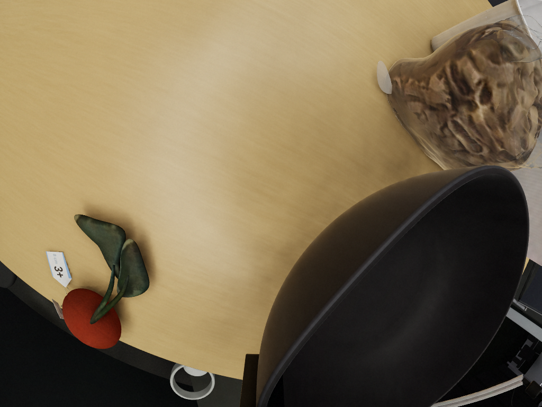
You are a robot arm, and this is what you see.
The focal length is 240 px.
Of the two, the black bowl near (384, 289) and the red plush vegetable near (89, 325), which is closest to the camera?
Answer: black bowl
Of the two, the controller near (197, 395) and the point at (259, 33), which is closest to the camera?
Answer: point at (259, 33)
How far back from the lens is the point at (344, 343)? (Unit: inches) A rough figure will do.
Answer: 5
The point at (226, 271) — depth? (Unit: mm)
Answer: 254
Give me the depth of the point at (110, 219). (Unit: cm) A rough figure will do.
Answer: 22
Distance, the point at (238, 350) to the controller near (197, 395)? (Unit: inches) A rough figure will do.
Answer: 9
